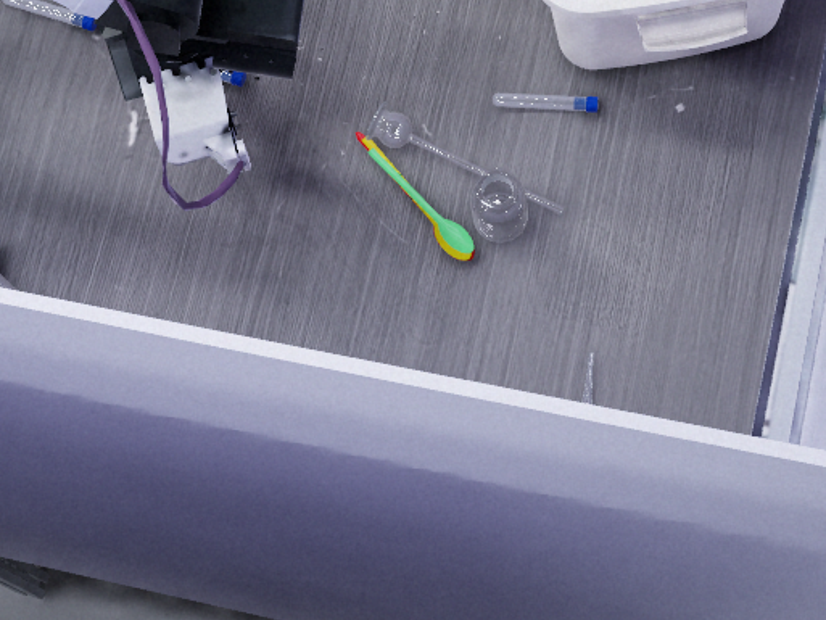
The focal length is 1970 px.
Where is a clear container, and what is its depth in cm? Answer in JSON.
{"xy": [503, 211], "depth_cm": 154.7}
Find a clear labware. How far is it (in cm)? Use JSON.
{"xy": [395, 124], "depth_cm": 160.9}
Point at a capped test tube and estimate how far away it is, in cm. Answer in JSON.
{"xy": [78, 20], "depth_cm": 168.0}
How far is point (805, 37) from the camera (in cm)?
164.2
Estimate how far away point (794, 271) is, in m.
1.593
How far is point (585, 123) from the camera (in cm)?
163.1
